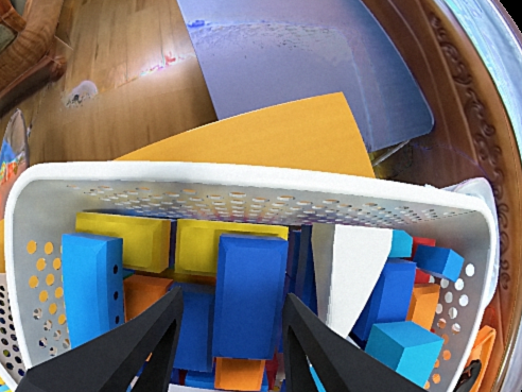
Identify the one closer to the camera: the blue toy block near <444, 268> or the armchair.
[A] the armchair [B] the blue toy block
[B]

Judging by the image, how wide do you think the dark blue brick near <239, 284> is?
1.3 inches

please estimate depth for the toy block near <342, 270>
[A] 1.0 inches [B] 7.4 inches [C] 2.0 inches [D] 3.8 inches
[D]

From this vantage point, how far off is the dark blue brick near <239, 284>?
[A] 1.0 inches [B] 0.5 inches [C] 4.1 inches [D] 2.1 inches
[C]

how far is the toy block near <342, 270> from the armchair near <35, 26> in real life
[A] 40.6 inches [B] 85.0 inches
[A]

